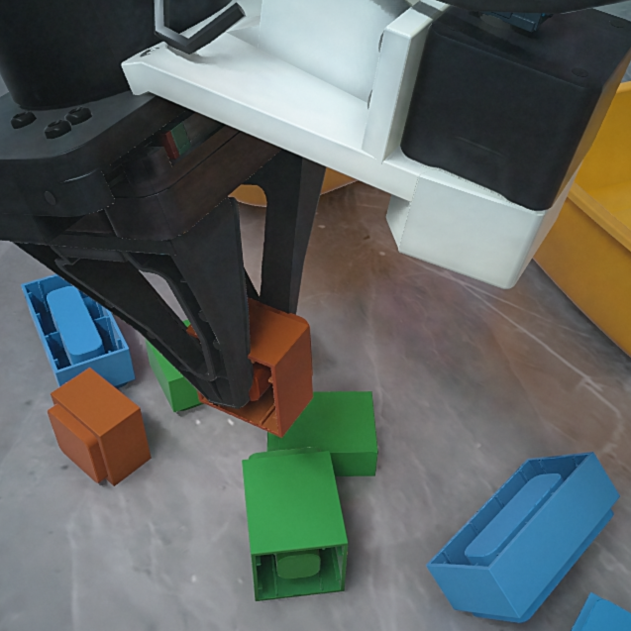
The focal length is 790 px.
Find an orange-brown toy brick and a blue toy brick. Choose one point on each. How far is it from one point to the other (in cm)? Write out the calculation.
Orange-brown toy brick: pixel (99, 449), depth ≈ 29.7 cm
Blue toy brick: pixel (545, 538), depth ≈ 25.6 cm
Gap in the image plane ≈ 15.7 cm
Depth gap = 29.7 − 25.6 = 4.1 cm
Distance = √(gap in the image plane² + depth gap²) = √(15.7² + 4.1²) = 16.2 cm
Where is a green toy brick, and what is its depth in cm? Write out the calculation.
Position in the image: (288, 522)
Edges: (289, 448), (303, 596)
Span in pixels = √((303 − 289)² + (596 − 448)²) = 149 px
Physical span ≈ 5.2 cm
Distance from the camera = focal length × physical span ÷ span in pixels = 790 × 5.2 ÷ 149 = 27.6 cm
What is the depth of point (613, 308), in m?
0.34
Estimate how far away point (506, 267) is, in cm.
15.3
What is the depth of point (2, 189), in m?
0.16
